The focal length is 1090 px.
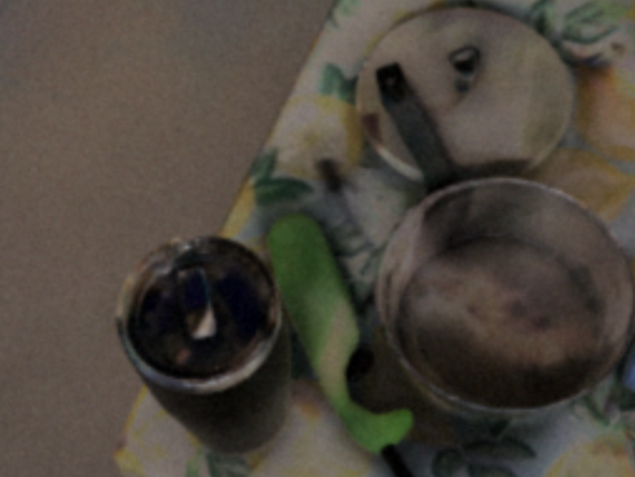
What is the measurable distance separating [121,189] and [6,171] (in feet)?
0.644

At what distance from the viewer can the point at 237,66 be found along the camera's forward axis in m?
1.780

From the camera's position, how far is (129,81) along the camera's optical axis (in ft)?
5.845

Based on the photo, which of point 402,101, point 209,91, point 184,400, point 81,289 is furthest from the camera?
point 209,91

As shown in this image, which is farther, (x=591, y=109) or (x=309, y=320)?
(x=591, y=109)

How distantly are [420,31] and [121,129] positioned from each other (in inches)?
39.30

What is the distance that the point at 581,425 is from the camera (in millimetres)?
701

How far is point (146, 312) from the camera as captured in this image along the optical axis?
1.912 ft

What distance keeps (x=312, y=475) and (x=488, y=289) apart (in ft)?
0.567

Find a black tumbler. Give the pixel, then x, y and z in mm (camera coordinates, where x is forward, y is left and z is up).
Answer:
(197, 297), at (578, 64, -31)

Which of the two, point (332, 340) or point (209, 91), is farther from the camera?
point (209, 91)

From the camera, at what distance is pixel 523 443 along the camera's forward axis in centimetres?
69.8

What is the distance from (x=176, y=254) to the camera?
59.1 centimetres

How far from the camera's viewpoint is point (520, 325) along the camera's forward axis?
0.733 metres

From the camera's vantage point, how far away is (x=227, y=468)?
702 mm

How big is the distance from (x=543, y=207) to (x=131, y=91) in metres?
1.156

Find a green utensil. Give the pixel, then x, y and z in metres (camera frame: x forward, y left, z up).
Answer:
(325, 317), at (0.723, -0.005, -0.052)

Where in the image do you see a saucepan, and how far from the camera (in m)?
(460, 297), 0.744 m

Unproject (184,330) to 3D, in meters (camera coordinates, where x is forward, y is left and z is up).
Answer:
(0.577, 0.071, -0.049)

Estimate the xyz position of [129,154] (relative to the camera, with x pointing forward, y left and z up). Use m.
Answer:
(1.717, 0.299, 0.134)
